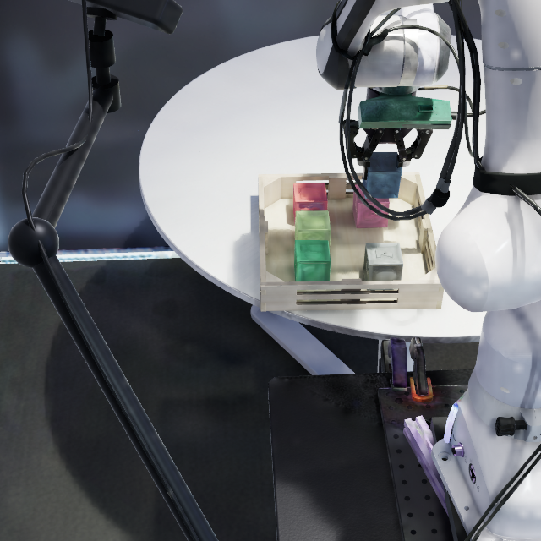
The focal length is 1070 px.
### From the camera, how far is the surface at 329,487 in metres? Roughly is fine. Number only.
1.3

### Is the surface at 246,413 less than 1 metre away from where the picture was taken?
no

### Range to the surface at 283,8 in metres? Roughly is fine. Number only.
2.5

